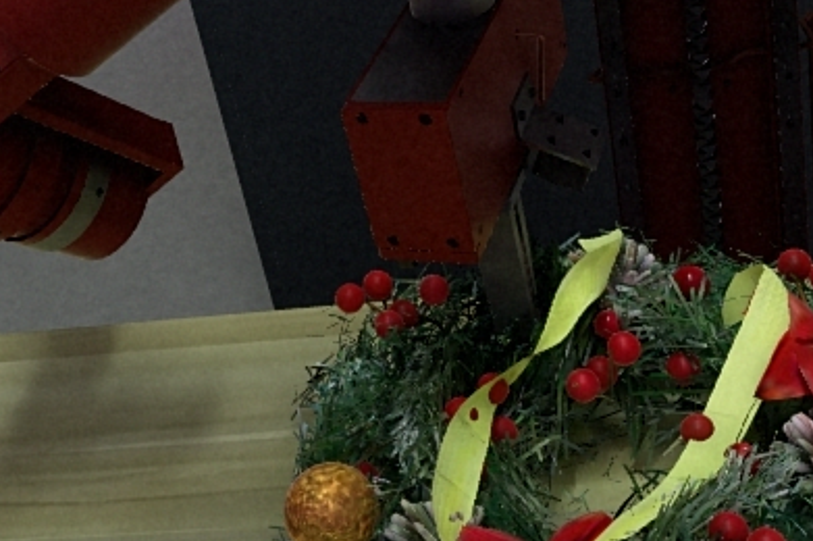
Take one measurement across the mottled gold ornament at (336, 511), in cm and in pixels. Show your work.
Physical span ≈ 3.9 cm
Opposite edges: (282, 511), (380, 511)
Span in the image = 380 − 282 = 98 px
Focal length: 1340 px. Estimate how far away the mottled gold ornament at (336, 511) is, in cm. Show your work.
Depth = focal length × physical span / span in the image = 1340 × 3.9 / 98 = 53.3 cm
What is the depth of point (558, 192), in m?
1.746
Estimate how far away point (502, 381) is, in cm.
58.1
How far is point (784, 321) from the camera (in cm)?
57.0
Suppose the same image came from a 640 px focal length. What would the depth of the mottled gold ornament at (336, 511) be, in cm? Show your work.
Depth = focal length × physical span / span in the image = 640 × 3.9 / 98 = 25.5 cm
